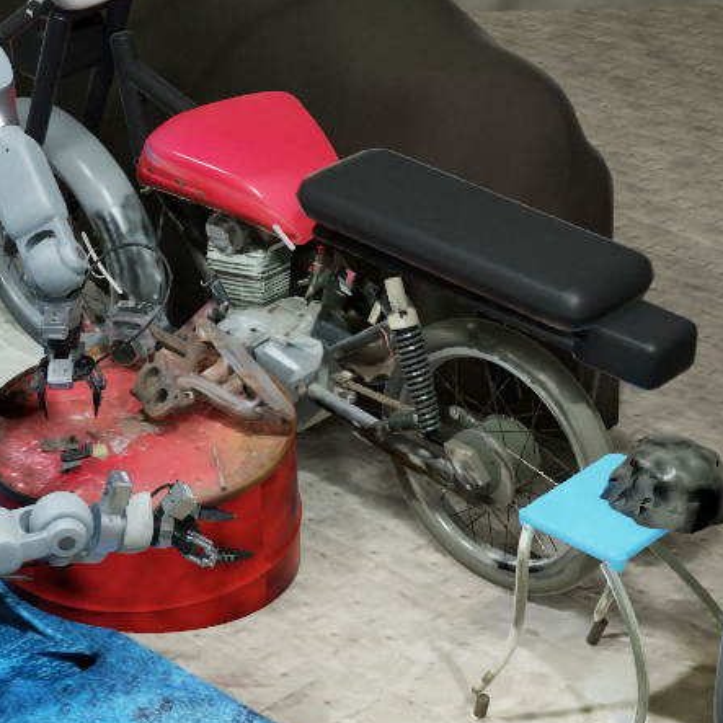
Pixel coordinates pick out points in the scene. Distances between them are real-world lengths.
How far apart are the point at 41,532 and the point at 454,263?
86.5 centimetres

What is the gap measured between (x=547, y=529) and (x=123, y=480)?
2.220ft

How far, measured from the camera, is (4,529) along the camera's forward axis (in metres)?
3.292

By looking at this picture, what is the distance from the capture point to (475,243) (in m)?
3.727

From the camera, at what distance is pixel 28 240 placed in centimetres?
368.7

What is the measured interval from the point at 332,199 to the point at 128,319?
0.499 meters

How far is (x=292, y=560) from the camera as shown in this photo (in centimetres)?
407.3

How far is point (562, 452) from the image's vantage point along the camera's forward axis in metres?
4.081

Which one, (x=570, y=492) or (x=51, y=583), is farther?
(x=51, y=583)

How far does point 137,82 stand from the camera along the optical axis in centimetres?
429.3

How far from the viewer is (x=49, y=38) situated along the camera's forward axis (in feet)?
13.917

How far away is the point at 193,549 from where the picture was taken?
3.390 metres

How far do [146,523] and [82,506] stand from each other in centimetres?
10.2

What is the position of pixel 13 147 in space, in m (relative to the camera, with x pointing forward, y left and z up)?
(3.685, 0.570, 0.351)

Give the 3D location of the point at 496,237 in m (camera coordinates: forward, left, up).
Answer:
(3.749, -0.228, 0.208)

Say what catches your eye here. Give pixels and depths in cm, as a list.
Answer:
- blue stool [565, 518]: 351.7 cm
- rusty exhaust manifold [181, 387]: 397.4 cm

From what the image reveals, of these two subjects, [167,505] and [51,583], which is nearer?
[167,505]

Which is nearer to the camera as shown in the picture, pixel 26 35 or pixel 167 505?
pixel 167 505
